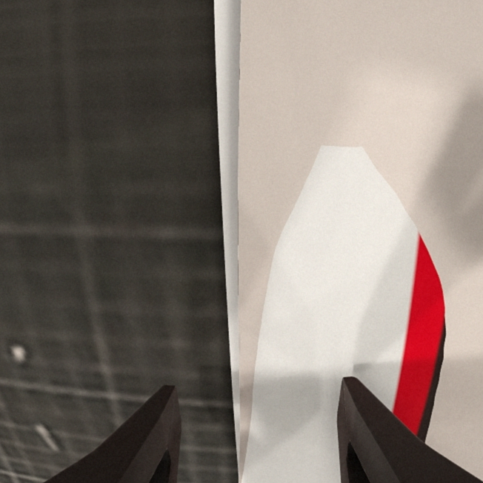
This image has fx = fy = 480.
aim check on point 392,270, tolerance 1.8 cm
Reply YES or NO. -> NO
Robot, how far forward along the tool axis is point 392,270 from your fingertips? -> 0.8 cm
